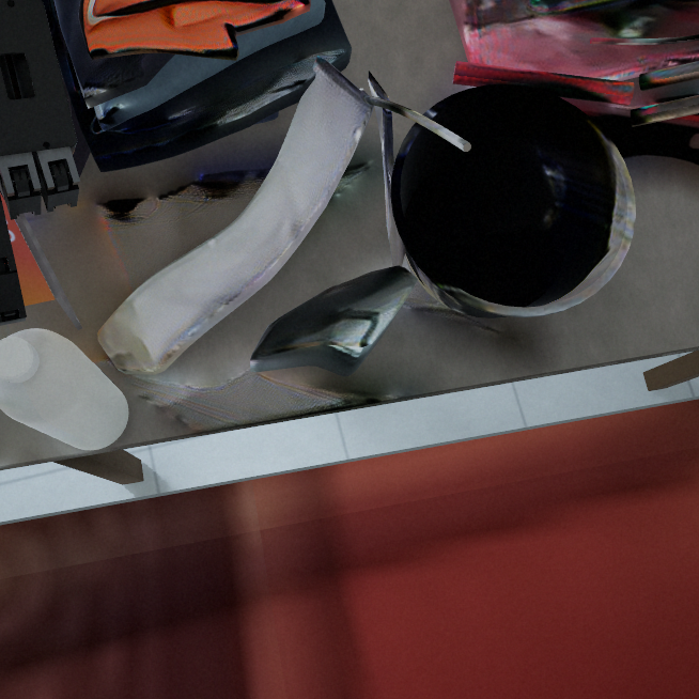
(1) How far from the camera would you say the spot at pixel 75,369 is?
Solution: Approx. 23.6 inches
(2) Length of the straight line joining the black basin near 487,245 and the white plastic bottle near 63,392?
Solution: Approx. 20.5 inches
(3) What's the distance to the black basin near 487,245 from the camera position?
Solution: Approx. 36.0 inches
(4) I'd like to know how much farther the spot at pixel 322,50 is than the white plastic bottle near 63,392 from where the camera is.
Solution: Approx. 9.2 inches
(5) Checking: how far is the spot at pixel 500,294 from my camera right now?
Solution: Approx. 35.5 inches
(6) Pick the nearer of the spot at pixel 180,32 and the spot at pixel 614,213.
Solution: The spot at pixel 180,32
(7) how far apart the spot at pixel 585,201 and the spot at pixel 322,50
Solution: Approx. 13.2 inches
(8) Estimate how far from the lens the spot at pixel 585,201 is.
Solution: Approx. 34.9 inches
